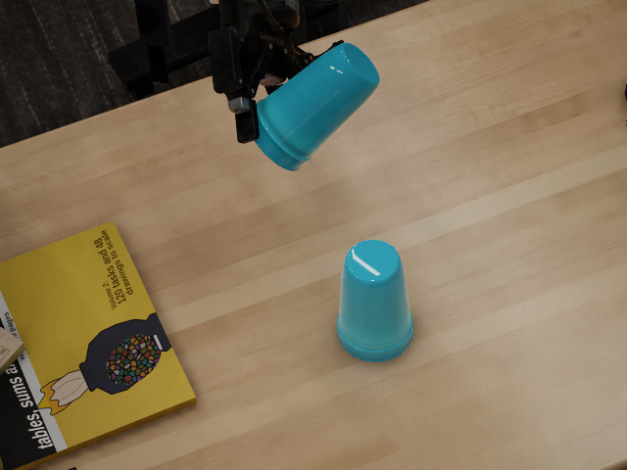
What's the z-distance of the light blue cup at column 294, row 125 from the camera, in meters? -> about 2.20m
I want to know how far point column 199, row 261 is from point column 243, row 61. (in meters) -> about 0.23m
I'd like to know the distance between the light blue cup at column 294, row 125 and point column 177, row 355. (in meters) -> about 0.26m
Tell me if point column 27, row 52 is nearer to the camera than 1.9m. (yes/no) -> no
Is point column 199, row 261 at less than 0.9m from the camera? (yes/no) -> no
